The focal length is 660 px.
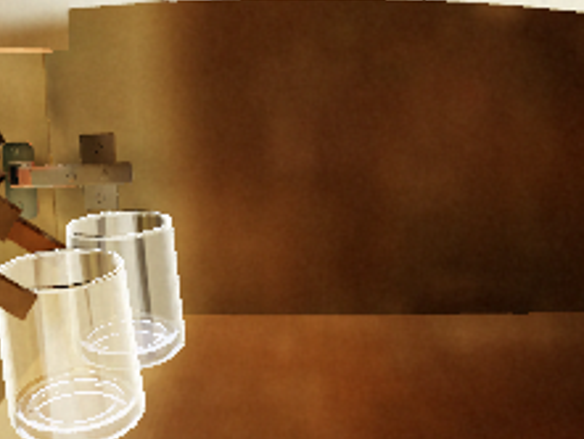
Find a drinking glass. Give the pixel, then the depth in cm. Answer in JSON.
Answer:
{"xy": [80, 326], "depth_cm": 30.1}

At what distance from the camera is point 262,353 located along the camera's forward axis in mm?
436

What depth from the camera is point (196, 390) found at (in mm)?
384

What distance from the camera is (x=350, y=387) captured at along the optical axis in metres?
0.388

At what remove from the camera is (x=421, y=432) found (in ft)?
1.103

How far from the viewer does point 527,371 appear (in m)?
0.403

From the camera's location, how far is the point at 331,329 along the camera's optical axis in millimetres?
476

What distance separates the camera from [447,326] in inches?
18.84

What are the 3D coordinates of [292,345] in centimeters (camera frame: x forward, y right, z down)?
(44.9, 0.0, 8.7)

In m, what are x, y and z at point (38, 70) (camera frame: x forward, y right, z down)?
(0.460, -0.190, -0.115)

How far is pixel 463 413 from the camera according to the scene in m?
0.354
